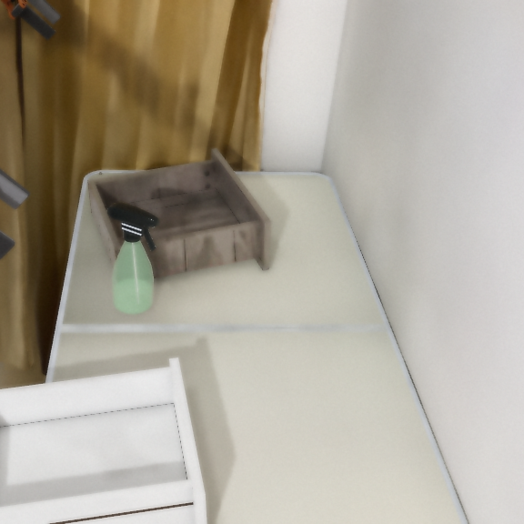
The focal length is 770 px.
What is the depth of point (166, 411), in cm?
115.0
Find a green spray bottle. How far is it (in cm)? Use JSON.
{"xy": [124, 278], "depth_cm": 134.8}
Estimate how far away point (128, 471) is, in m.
1.061
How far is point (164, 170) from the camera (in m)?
1.671
